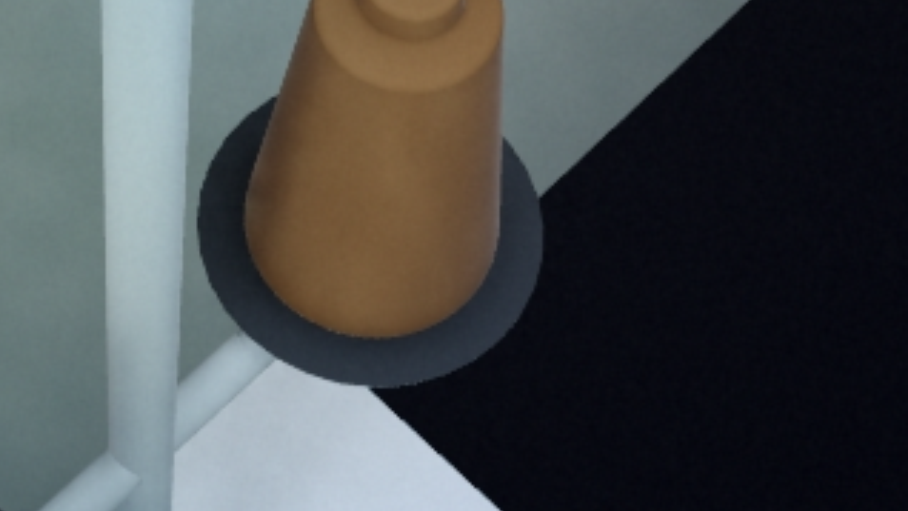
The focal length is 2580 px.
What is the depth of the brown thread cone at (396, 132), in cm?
60.6
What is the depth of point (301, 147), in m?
0.588
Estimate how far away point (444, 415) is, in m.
1.647
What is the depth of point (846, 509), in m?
1.621
